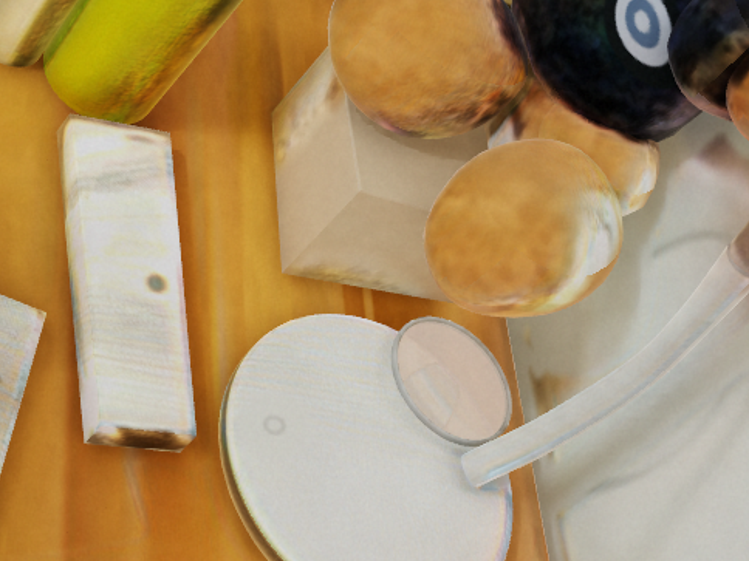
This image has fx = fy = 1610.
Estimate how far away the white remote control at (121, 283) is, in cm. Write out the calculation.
Actual span: about 4.9 cm
Endpoints: (71, 288), (182, 278)
Apparent span = sqrt((182 - 71)^2 + (288 - 278)^2) = 111 px
Depth = focal length * actual span / apparent span = 1610 * 4.9 / 111 = 71.1 cm
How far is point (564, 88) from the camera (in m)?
0.753
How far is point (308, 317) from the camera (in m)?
0.742
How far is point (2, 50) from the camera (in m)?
0.743
